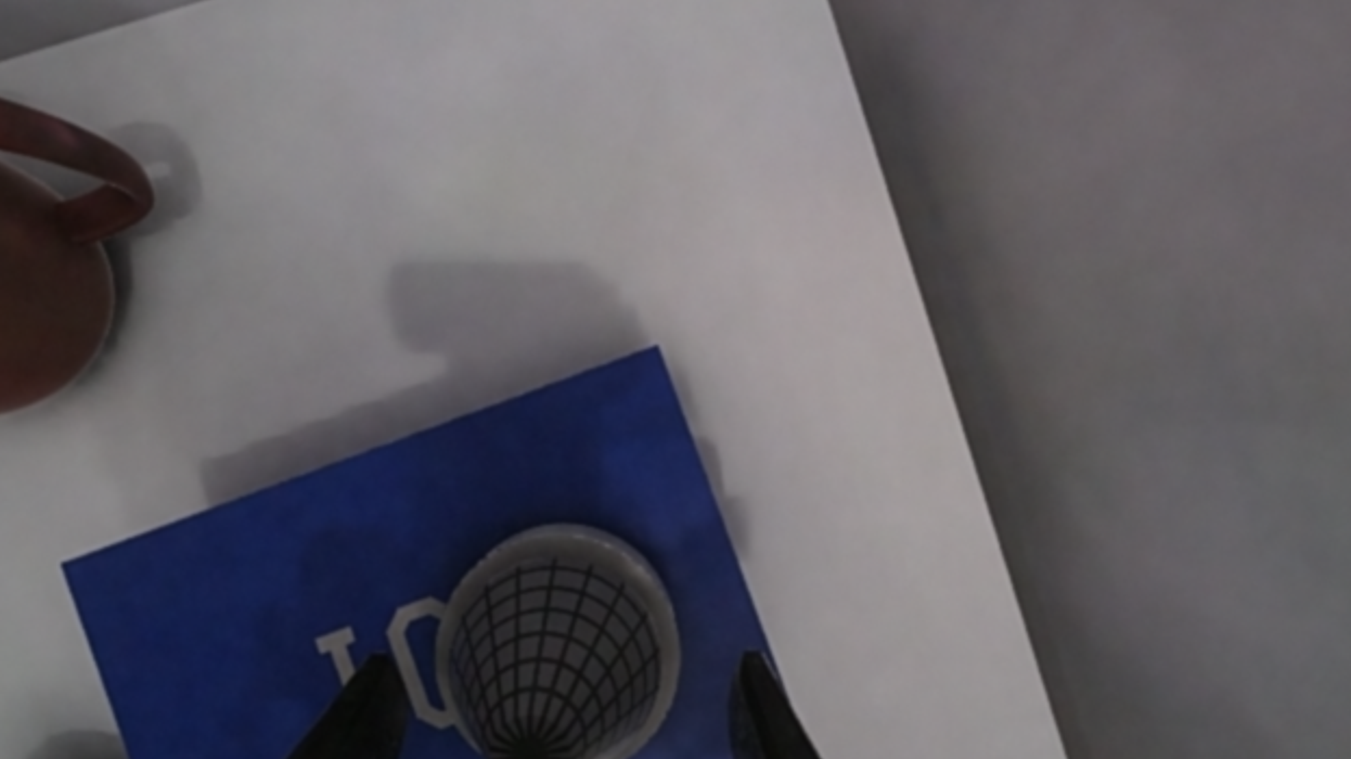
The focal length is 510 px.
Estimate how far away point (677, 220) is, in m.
0.191
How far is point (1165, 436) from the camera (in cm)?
15.3
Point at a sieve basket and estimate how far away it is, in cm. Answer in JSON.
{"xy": [582, 610], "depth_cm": 10.8}
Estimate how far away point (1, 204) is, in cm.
15.0
